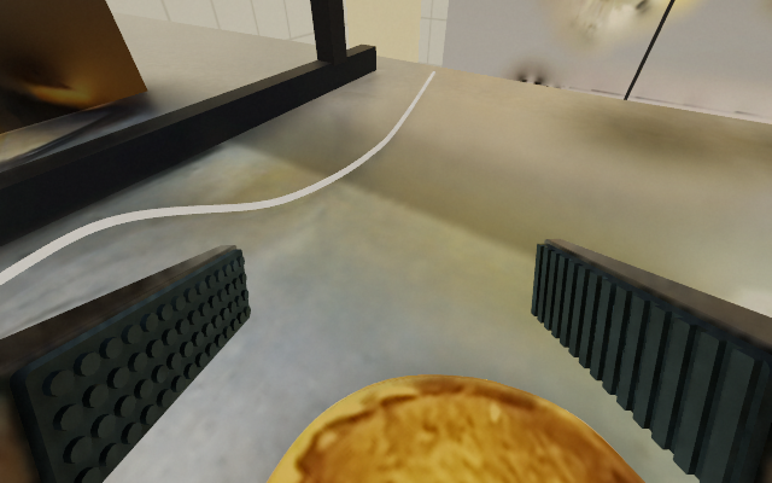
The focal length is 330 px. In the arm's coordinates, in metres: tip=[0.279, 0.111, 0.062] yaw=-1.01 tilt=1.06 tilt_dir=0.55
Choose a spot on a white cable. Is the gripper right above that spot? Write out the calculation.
White cable: pixel (171, 210)
Spot straight below the gripper: (388, 349)
Offset right in the picture: about -0.116 m
Offset up in the picture: about 0.064 m
Picture right, in the arm's axes = (cos(yaw), sin(yaw)) = (cos(-1.01), sin(-1.01)) = (0.532, -0.847)
Picture up, in the arm's axes = (-sin(yaw), cos(yaw)) = (0.847, 0.532)
Move = offset right * picture right + offset up * picture up = -0.116 * (0.532, -0.847) + 0.064 * (0.847, 0.532) = (-0.008, 0.132) m
Goal = tip + move = (0.279, 0.111) + (-0.008, 0.132) = (0.271, 0.243) m
Distance to move = sqrt((-0.008)^2 + 0.132^2) = 0.132 m
Lined up (within 0.02 m)? 0.132 >= 0.02, so no
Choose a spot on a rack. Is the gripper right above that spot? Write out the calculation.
Rack: pixel (57, 192)
Spot straight below the gripper: (388, 349)
Offset right in the picture: about -0.211 m
Offset up in the picture: about 0.099 m
Picture right, in the arm's axes = (cos(yaw), sin(yaw)) = (cos(-1.01), sin(-1.01)) = (0.532, -0.847)
Picture up, in the arm's axes = (-sin(yaw), cos(yaw)) = (0.847, 0.532)
Move = offset right * picture right + offset up * picture up = -0.211 * (0.532, -0.847) + 0.099 * (0.847, 0.532) = (-0.028, 0.231) m
Goal = tip + move = (0.279, 0.111) + (-0.028, 0.231) = (0.251, 0.342) m
Distance to move = sqrt((-0.028)^2 + 0.231^2) = 0.233 m
Lined up (within 0.02 m)? 0.233 >= 0.02, so no
